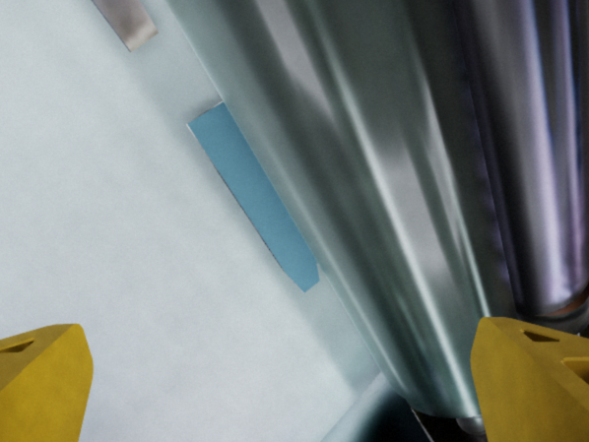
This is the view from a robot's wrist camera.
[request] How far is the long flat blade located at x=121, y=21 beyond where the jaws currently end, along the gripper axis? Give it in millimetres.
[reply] 92 millimetres.
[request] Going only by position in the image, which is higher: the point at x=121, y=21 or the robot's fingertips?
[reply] The point at x=121, y=21 is higher in the image.
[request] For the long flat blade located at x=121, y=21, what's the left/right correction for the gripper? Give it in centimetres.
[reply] Should be 5.0 centimetres to the left.
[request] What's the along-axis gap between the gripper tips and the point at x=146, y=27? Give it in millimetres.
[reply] It's 96 millimetres.
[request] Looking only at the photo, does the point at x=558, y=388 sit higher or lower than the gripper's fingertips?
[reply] The point at x=558, y=388 is lower in the photo.
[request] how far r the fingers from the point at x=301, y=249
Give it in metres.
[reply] About 0.129 metres from the point at x=301, y=249.
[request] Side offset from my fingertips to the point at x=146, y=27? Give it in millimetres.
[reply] Maybe 44 millimetres to the left.
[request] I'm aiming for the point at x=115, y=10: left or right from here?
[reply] Confirmed: left.
